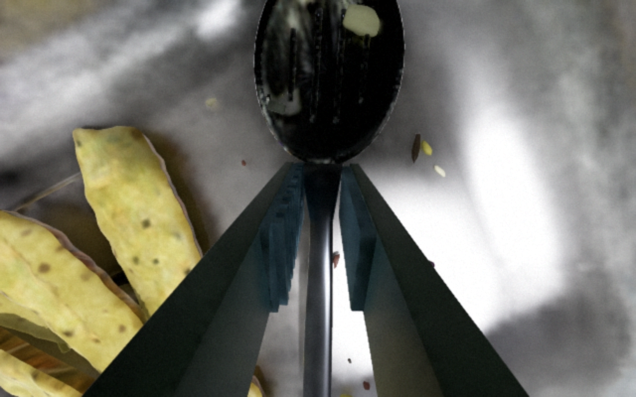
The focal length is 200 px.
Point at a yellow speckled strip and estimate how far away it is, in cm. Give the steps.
Position in the image: (139, 212)
Edge pixels: (100, 229), (177, 193)
Apparent size = sqrt((177 - 100)^2 + (229 - 193)^2) = 85 px
Actual size: about 4.8 cm
Distance from the camera = focal length * actual size / apparent size = 200 * 4.8 / 85 = 11.3 cm
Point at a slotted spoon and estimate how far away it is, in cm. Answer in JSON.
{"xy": [319, 56], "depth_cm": 8.3}
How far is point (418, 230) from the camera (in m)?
0.116
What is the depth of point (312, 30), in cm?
8.2
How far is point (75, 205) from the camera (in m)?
0.123
